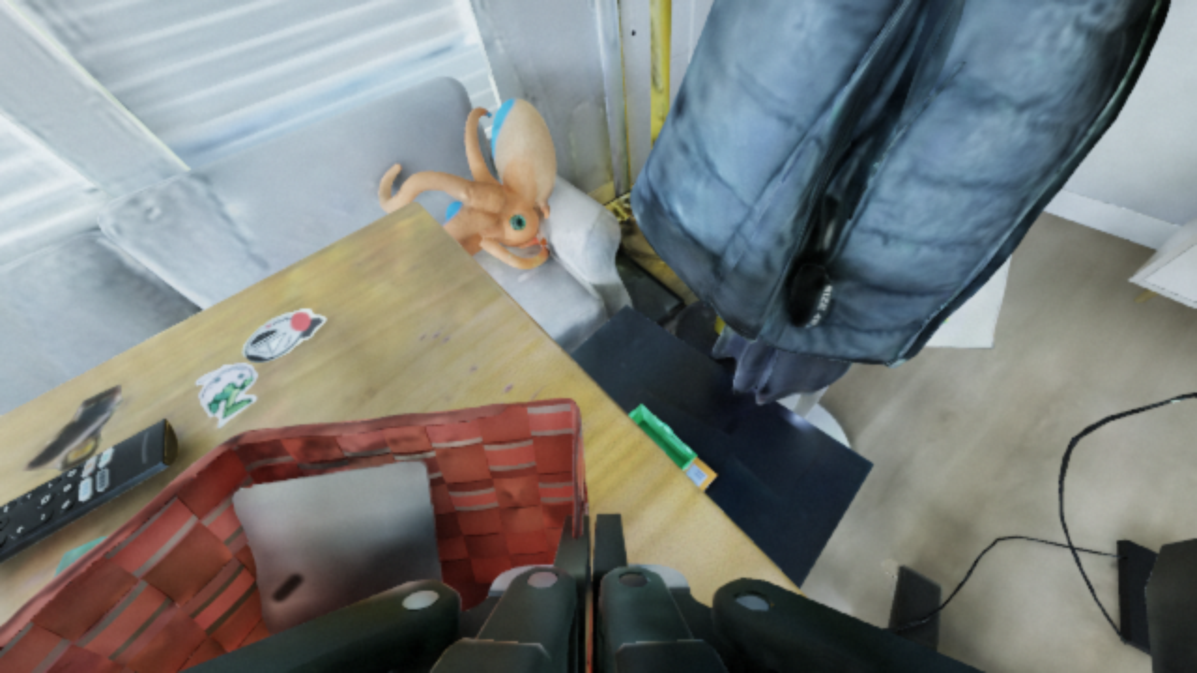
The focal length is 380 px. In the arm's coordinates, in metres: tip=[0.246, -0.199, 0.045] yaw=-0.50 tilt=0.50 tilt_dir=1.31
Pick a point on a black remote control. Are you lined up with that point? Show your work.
Black remote control: pixel (131, 462)
Going straight down, the gripper lands at: (619, 575)
Error right in the picture ~ -0.295 m
Error up in the picture ~ 0.059 m
Picture right, in the arm's axes = (cos(yaw), sin(yaw)) = (cos(-0.50), sin(-0.50)) = (0.878, -0.479)
Picture up, in the arm's axes = (-sin(yaw), cos(yaw)) = (0.479, 0.878)
Move = error right * picture right + error up * picture up = -0.295 * (0.878, -0.479) + 0.059 * (0.479, 0.878) = (-0.231, 0.193) m
Target = tip + move = (0.246, -0.199) + (-0.231, 0.193) = (0.015, -0.006) m
Length of the move = sqrt((-0.231)**2 + 0.193**2) = 0.301 m
Lined up (within 0.02 m)? 0.301 >= 0.02, so no
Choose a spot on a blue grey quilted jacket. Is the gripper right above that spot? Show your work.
Blue grey quilted jacket: pixel (795, 200)
Going straight down, the gripper lands at: (619, 575)
Error right in the picture ~ 0.158 m
Error up in the picture ~ 0.269 m
Picture right, in the arm's axes = (cos(yaw), sin(yaw)) = (cos(-0.50), sin(-0.50)) = (0.878, -0.479)
Picture up, in the arm's axes = (-sin(yaw), cos(yaw)) = (0.479, 0.878)
Move = error right * picture right + error up * picture up = 0.158 * (0.878, -0.479) + 0.269 * (0.479, 0.878) = (0.268, 0.161) m
Target = tip + move = (0.246, -0.199) + (0.268, 0.161) = (0.514, -0.038) m
Length of the move = sqrt(0.268**2 + 0.161**2) = 0.313 m
Lined up (within 0.02 m)? 0.313 >= 0.02, so no
